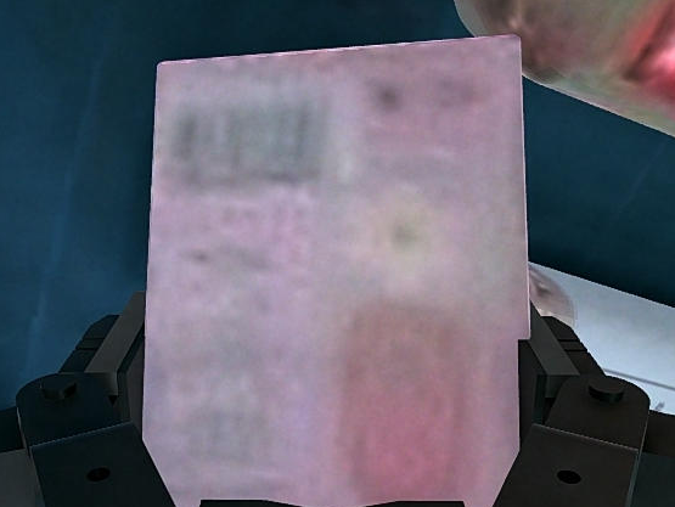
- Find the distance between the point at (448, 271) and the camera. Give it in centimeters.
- around 13.0 cm
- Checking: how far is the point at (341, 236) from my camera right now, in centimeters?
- around 13.0 cm
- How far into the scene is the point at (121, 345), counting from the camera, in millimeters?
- around 126 mm
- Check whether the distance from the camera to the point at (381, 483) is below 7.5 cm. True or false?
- false
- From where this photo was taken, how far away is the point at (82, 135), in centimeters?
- around 18.4 cm
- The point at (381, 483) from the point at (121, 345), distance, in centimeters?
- around 4.9 cm
